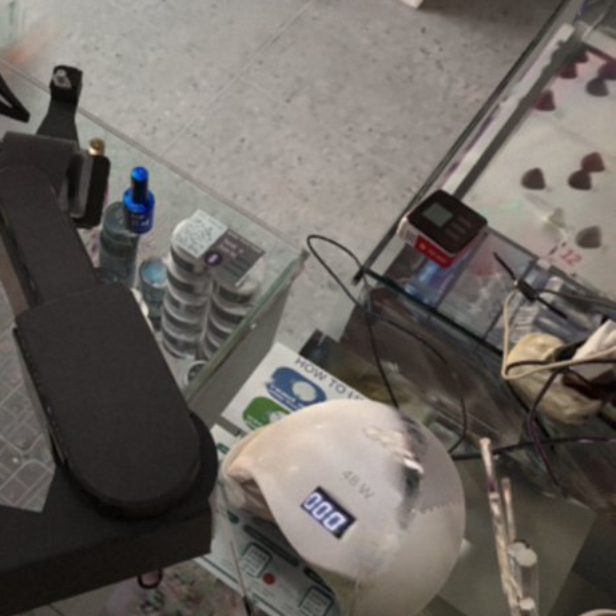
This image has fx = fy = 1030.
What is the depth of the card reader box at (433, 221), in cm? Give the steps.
Real size ≈ 7.4 cm
Endpoints: (413, 207), (470, 247)
Apparent size = sqrt((470 - 413)^2 + (247 - 207)^2) = 70 px
Depth = focal length * real size / apparent size = 1030 * 7.4 / 70 = 108.9 cm
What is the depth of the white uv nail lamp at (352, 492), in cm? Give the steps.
Real size ≈ 19.7 cm
Endpoints: (286, 415), (437, 591)
Apparent size = sqrt((437 - 286)^2 + (591 - 415)^2) = 232 px
Depth = focal length * real size / apparent size = 1030 * 19.7 / 232 = 87.5 cm
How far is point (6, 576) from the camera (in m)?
0.60
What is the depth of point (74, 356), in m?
0.67
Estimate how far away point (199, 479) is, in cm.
63.5
